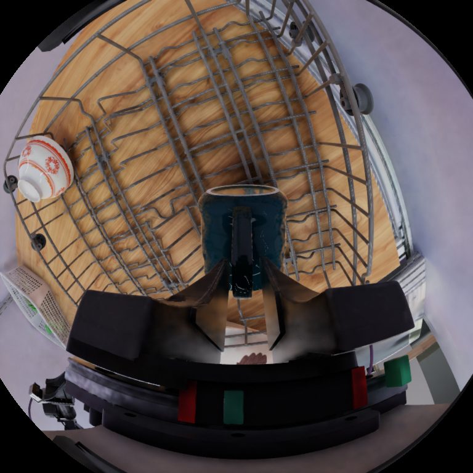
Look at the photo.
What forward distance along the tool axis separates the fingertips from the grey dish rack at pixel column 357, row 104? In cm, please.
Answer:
6 cm.
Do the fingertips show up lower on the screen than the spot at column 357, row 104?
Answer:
Yes.
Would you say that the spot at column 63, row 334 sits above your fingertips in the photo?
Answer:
No.
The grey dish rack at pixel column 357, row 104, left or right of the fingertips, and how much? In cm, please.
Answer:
8 cm right.
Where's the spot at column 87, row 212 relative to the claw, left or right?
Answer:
Left.
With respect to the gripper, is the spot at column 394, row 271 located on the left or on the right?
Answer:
Right.
